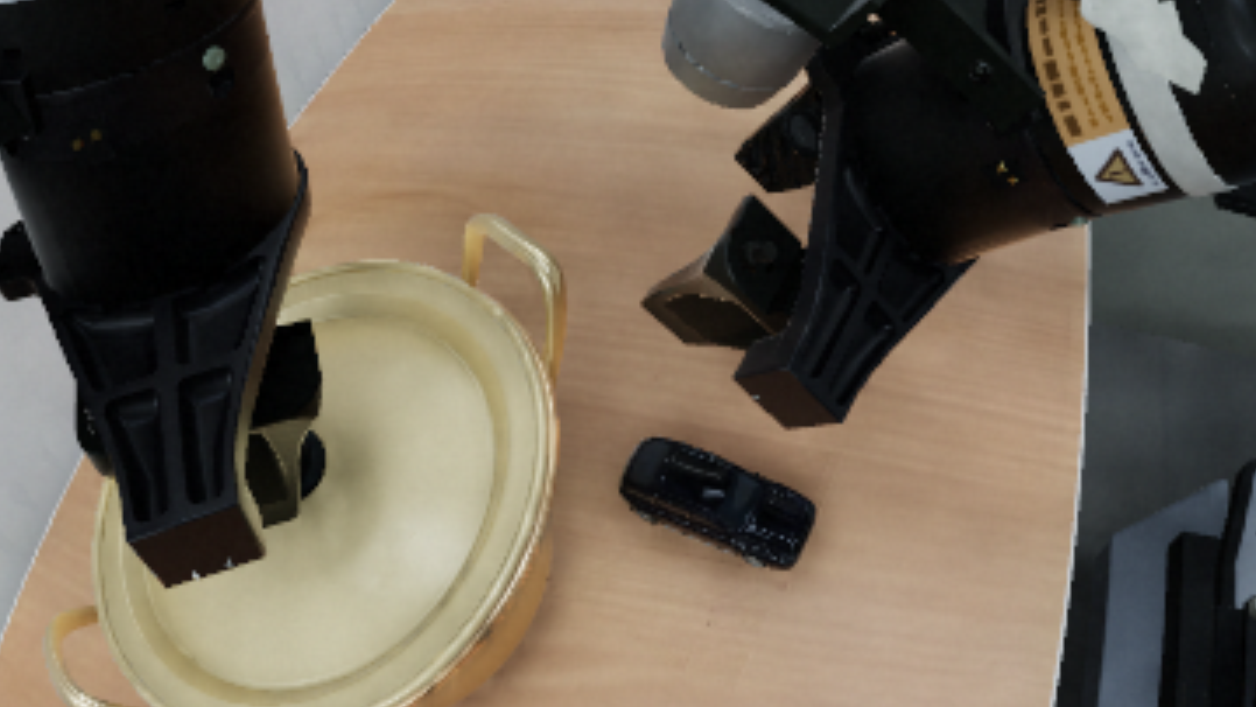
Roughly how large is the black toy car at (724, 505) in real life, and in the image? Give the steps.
Real size ≈ 6.7 cm
Endpoints: (626, 465), (808, 540)
Size in the image = √((808 - 626)² + (540 - 465)²) = 197 px
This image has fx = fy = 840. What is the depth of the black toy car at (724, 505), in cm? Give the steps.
Distance from the camera = focal length · real size / size in the image = 840 · 6.7 / 197 = 28.6 cm
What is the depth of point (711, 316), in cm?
24.5
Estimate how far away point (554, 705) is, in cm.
27.0
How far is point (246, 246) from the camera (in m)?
0.143
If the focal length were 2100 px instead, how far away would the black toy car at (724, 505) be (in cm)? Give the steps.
Distance from the camera = focal length · real size / size in the image = 2100 · 6.7 / 197 = 71.4 cm
